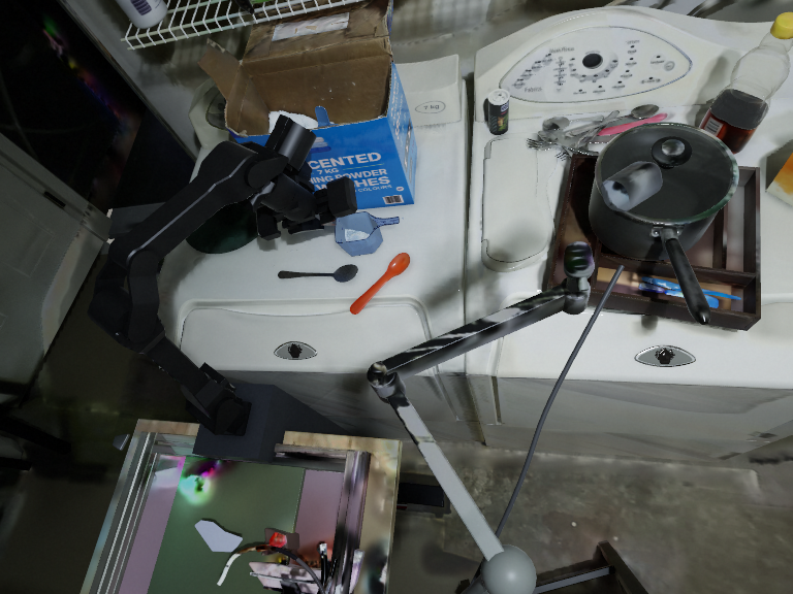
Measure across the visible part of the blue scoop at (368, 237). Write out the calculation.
True size ≈ 8.5 cm
Opposite edges: (364, 211), (371, 253)
Size in pixels = sqrt((371 - 364)^2 + (253 - 211)^2) = 43 px
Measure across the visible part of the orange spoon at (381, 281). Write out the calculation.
True size ≈ 16.1 cm
Opposite edges: (351, 312), (408, 254)
Size in pixels = sqrt((408 - 351)^2 + (312 - 254)^2) = 81 px
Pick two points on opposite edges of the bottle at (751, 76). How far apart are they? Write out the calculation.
True size ≈ 7.7 cm
Opposite edges: (734, 66), (776, 91)
Size in pixels = sqrt((776 - 734)^2 + (91 - 66)^2) = 49 px
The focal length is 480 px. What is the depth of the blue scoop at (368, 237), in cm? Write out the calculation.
Depth = focal length * true size / size in pixels = 480 * 8.5 / 43 = 94.9 cm
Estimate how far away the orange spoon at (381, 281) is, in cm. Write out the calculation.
Depth = focal length * true size / size in pixels = 480 * 16.1 / 81 = 95.4 cm
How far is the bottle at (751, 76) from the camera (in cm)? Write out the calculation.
Depth = focal length * true size / size in pixels = 480 * 7.7 / 49 = 75.4 cm
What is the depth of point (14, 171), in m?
1.843
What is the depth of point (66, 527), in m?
1.806
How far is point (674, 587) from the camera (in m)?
1.344
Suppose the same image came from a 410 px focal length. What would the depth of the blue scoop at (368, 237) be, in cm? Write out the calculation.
Depth = focal length * true size / size in pixels = 410 * 8.5 / 43 = 81.0 cm
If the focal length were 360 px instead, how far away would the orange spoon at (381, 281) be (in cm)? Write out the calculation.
Depth = focal length * true size / size in pixels = 360 * 16.1 / 81 = 71.6 cm
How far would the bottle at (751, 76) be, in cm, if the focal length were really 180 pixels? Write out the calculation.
Depth = focal length * true size / size in pixels = 180 * 7.7 / 49 = 28.3 cm
